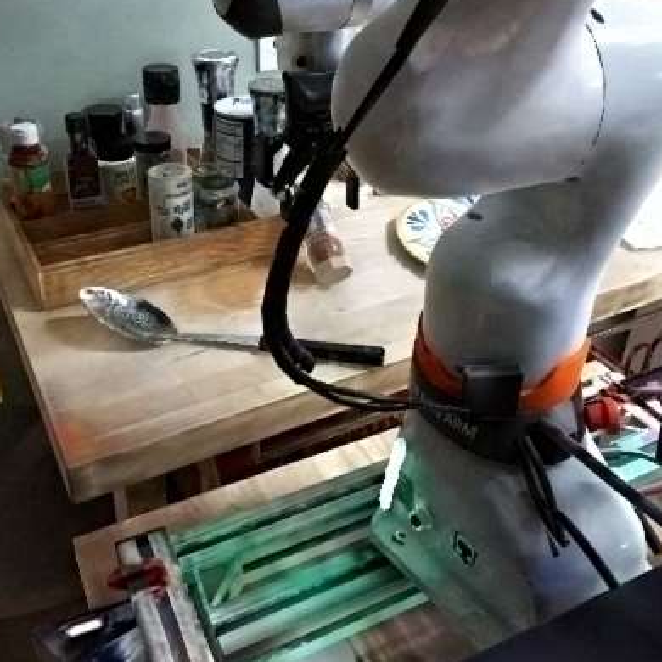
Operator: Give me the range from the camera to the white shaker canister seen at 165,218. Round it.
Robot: Close to 84 cm.
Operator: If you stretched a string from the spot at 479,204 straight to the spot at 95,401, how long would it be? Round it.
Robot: roughly 39 cm
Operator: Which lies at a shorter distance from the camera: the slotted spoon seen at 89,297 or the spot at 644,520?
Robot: That's the spot at 644,520.
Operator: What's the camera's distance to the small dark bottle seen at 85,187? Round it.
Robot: Maybe 90 cm.
